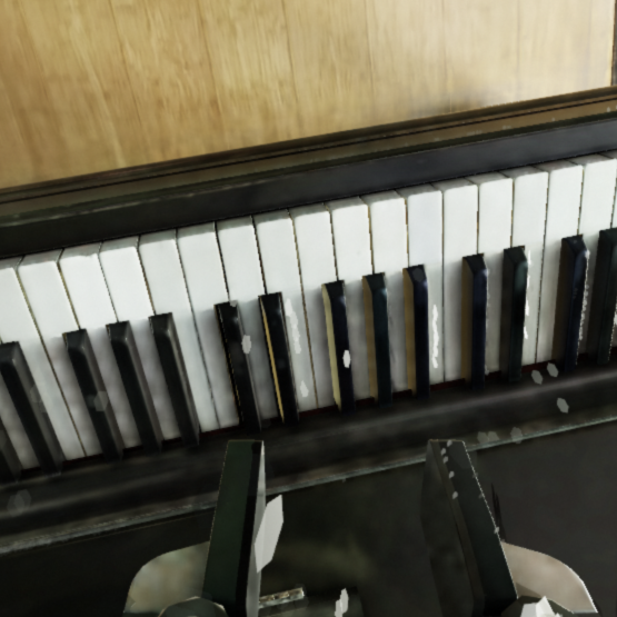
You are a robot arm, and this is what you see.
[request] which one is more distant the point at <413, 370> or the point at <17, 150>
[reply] point at <17, 150>
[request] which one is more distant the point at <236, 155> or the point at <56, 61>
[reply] point at <56, 61>
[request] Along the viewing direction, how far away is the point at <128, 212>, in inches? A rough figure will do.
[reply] 15
